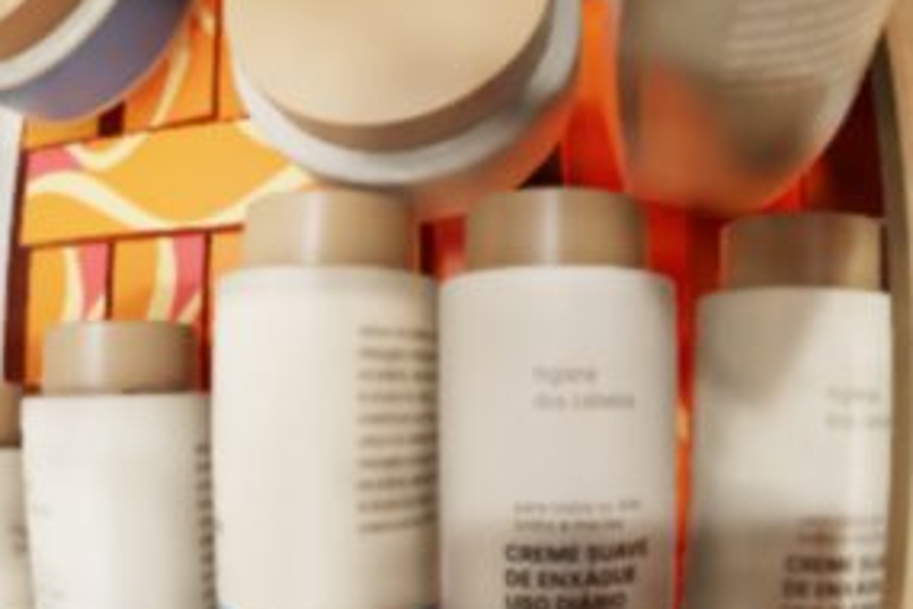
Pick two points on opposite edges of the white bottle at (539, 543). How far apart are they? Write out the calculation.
Real size: about 5.4 cm
Edge pixels: (442, 543), (675, 543)
Size in pixels = 675 - 442 = 233 px
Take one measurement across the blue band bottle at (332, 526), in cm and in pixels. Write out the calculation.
Real size: about 5.4 cm
Edge pixels: (214, 528), (438, 526)
Size in pixels = sqrt((438 - 214)^2 + (528 - 526)^2) = 224 px
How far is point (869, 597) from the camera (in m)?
0.151
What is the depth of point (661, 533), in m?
0.163
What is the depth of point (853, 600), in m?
0.150
